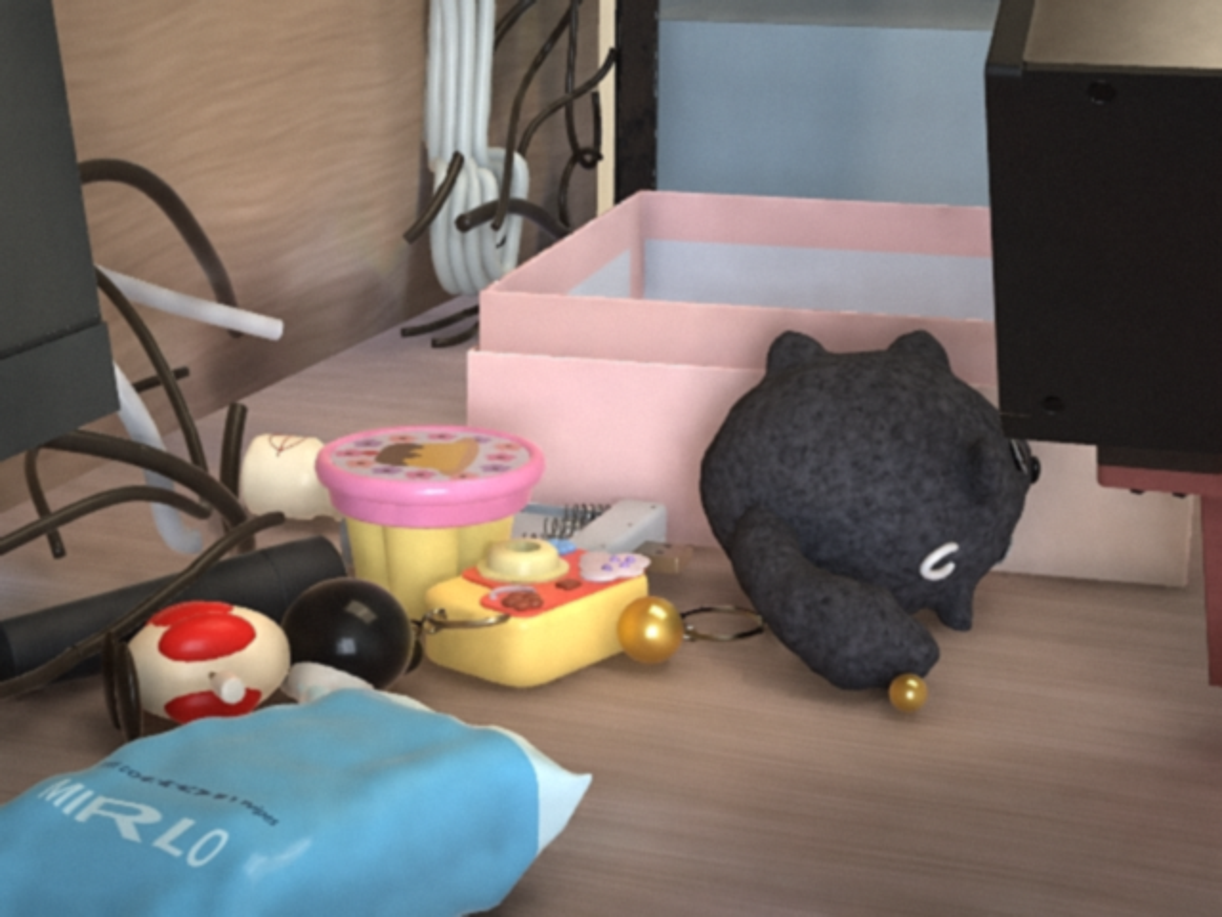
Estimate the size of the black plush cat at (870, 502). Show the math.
Physical size ≈ 7.5 cm
Edge pixels: (727, 414), (986, 574)
Size in pixels = √((986 − 727)² + (574 − 414)²) = 304 px
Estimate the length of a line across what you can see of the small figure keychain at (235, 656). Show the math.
Physical size ≈ 8.0 cm
Edge pixels: (101, 683), (446, 614)
Size in pixels = √((446 − 101)² + (683 − 614)²) = 352 px
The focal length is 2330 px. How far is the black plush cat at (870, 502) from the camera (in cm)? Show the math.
Depth = focal length × physical size ÷ size in pixels = 2330 × 7.5 ÷ 304 = 57.5 cm
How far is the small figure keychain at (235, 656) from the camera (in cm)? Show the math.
Depth = focal length × physical size ÷ size in pixels = 2330 × 8.0 ÷ 352 = 53.0 cm
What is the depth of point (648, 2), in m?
0.892
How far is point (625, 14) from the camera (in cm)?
89.6
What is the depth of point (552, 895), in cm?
43.1
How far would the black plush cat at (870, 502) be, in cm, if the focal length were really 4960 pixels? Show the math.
Depth = focal length × physical size ÷ size in pixels = 4960 × 7.5 ÷ 304 = 122.4 cm
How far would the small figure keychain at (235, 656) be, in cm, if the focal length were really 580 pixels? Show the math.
Depth = focal length × physical size ÷ size in pixels = 580 × 8.0 ÷ 352 = 13.2 cm
